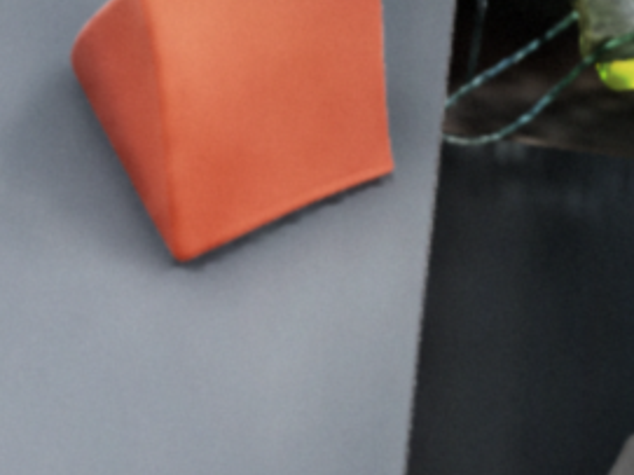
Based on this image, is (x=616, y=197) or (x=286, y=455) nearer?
(x=286, y=455)

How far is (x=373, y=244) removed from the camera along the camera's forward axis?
1.013 ft

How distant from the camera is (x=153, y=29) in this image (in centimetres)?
27.8

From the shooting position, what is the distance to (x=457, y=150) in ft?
3.920

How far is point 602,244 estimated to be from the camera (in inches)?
45.84

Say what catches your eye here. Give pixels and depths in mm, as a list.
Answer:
- red block [232, 54]: 287 mm

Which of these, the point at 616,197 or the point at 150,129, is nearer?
the point at 150,129

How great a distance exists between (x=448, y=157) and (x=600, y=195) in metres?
0.106

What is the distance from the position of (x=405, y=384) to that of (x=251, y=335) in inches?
1.08

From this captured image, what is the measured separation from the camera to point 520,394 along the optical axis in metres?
1.104

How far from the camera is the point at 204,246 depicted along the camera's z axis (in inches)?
11.87

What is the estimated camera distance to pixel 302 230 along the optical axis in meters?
0.309

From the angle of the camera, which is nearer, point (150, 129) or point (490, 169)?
point (150, 129)

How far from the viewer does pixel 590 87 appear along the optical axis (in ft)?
4.034

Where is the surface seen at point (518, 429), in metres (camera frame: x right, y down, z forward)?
(0.125, 0.119, 1.092)

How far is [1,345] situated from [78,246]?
22 mm

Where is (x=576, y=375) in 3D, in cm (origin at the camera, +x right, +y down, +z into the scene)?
(16.5, 8.8, 111.3)
